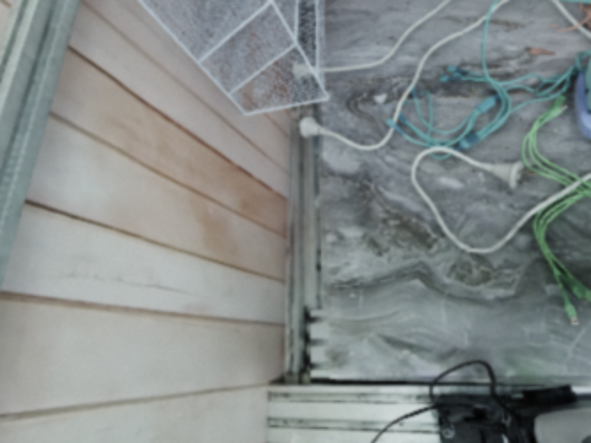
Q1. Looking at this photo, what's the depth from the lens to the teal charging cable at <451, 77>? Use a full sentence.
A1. The distance between the lens and the teal charging cable at <451, 77> is 607 millimetres.

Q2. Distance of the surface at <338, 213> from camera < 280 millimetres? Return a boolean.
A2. false

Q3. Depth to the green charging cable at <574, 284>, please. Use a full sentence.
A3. From where the picture was taken, the green charging cable at <574, 284> is about 488 millimetres away.

